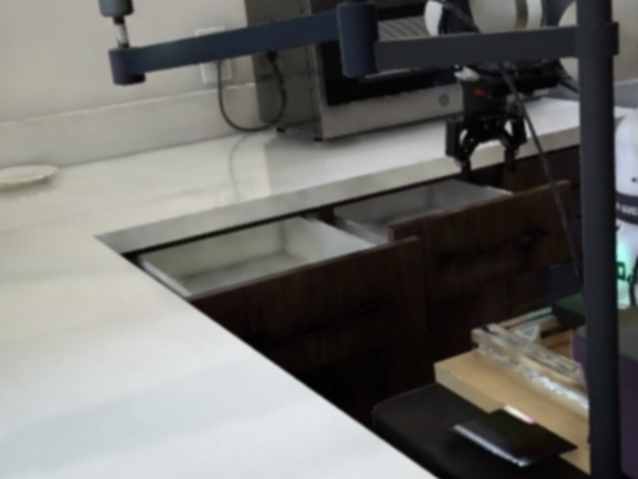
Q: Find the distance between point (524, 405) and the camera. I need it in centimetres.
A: about 108 centimetres
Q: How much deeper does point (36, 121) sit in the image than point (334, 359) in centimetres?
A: about 59 centimetres
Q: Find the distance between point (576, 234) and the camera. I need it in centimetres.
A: about 201 centimetres
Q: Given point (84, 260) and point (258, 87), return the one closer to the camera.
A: point (84, 260)
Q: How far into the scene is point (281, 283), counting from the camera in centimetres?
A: about 137 centimetres
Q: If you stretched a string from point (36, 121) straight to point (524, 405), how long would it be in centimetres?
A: about 132 centimetres
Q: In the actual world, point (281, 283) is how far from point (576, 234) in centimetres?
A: about 88 centimetres
